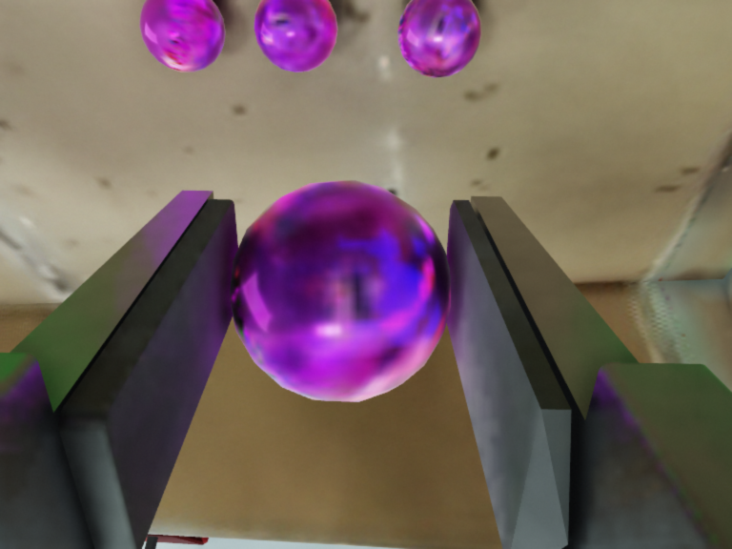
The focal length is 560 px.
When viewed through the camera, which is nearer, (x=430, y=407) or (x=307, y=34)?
(x=307, y=34)

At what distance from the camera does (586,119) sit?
0.810ft

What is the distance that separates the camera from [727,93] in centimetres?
23.1

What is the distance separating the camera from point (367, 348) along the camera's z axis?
0.06 m

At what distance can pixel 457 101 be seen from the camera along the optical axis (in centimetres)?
24.3

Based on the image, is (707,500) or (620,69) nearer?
(707,500)

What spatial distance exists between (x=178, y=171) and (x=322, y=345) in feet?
0.84

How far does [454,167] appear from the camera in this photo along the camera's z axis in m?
0.28

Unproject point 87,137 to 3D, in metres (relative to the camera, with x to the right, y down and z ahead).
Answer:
(-0.138, -0.068, 0.277)

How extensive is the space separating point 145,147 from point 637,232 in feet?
0.88

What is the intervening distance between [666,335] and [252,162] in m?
0.27

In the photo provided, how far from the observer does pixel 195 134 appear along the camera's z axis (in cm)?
27.0

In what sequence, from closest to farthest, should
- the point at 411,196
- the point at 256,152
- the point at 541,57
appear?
1. the point at 541,57
2. the point at 256,152
3. the point at 411,196

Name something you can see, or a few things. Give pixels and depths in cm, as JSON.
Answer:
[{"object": "purple bead", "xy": [327, 320], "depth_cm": 6.2}]

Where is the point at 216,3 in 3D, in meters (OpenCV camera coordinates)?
(-0.056, -0.102, 0.211)

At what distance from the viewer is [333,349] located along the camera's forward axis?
0.06 m

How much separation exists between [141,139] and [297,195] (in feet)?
0.78

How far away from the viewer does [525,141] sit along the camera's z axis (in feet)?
0.85
